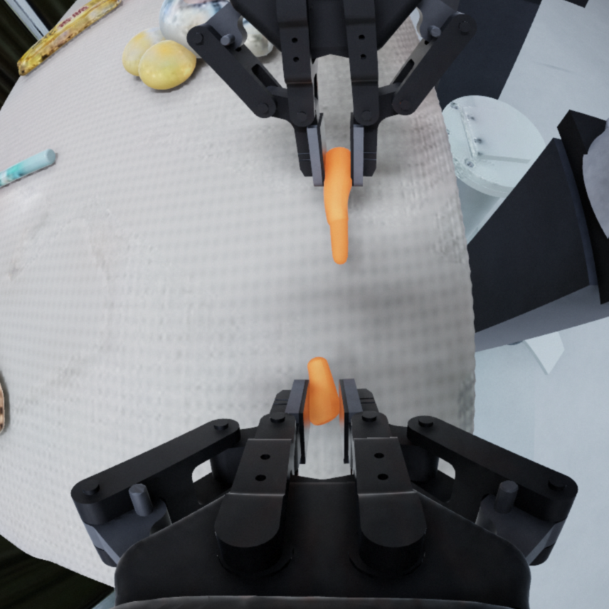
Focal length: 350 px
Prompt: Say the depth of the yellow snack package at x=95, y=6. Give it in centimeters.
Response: around 34 cm

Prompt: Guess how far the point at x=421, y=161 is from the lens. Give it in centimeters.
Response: around 24 cm

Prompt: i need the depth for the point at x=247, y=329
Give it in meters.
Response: around 0.22 m

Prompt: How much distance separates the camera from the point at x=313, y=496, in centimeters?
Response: around 7 cm

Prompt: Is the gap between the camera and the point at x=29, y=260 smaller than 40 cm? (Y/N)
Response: Y

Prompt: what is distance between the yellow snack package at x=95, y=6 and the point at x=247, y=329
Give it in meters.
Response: around 0.59 m

